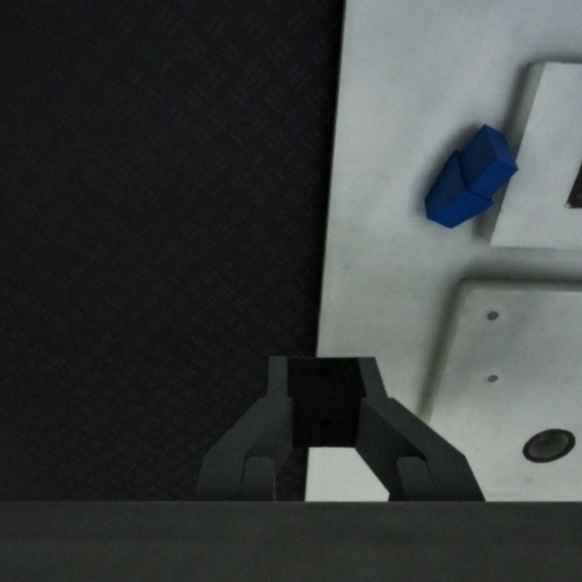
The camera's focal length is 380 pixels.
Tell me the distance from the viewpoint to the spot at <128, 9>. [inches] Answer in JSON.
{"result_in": 4}
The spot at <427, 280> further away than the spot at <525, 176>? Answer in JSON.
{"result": true}
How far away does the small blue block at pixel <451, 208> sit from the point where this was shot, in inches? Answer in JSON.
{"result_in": 4}
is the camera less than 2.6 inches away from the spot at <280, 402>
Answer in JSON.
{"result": false}
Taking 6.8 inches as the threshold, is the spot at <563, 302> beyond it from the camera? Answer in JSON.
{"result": false}
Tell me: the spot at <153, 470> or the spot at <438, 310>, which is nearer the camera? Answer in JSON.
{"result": "spot at <438, 310>"}
